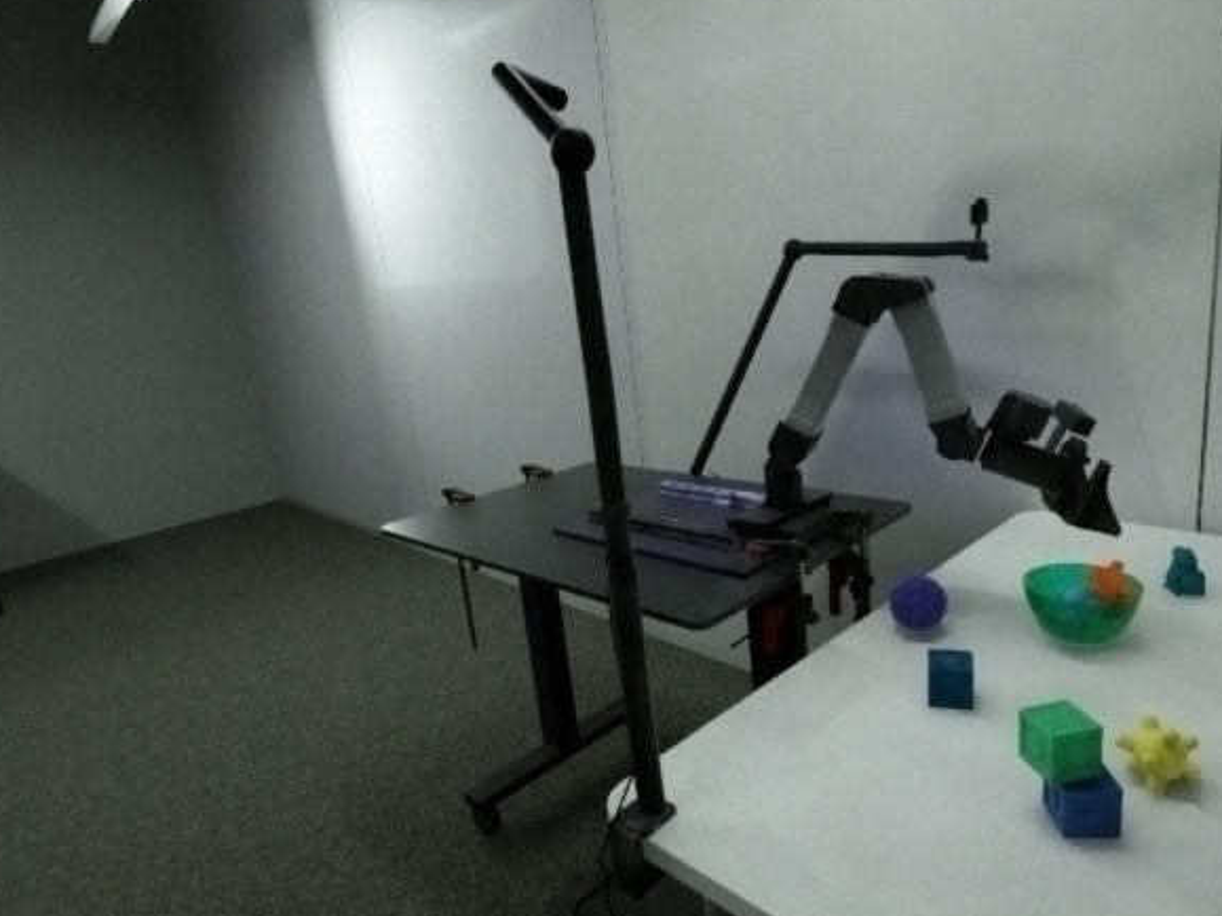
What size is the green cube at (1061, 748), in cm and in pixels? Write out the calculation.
True size ≈ 7.8 cm
Edge pixels: (1061, 701), (1061, 782)
Apparent size = 782 - 701 = 81 px
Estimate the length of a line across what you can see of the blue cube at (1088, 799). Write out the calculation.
True size ≈ 7.8 cm
Edge pixels: (1043, 799), (1122, 799)
Apparent size = 1122 - 1043 = 79 px
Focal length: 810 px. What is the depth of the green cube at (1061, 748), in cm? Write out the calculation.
Depth = focal length × true size / apparent size = 810 × 7.8 / 81 = 78.0 cm
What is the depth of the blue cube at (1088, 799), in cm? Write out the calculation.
Depth = focal length × true size / apparent size = 810 × 7.8 / 79 = 80.0 cm
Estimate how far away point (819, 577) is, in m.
2.15
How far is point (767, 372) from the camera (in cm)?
210.7
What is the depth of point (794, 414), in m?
1.28
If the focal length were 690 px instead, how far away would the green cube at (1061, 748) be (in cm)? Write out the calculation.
Depth = focal length × true size / apparent size = 690 × 7.8 / 81 = 66.4 cm
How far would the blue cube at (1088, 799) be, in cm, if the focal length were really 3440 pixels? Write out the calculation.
Depth = focal length × true size / apparent size = 3440 × 7.8 / 79 = 339.6 cm
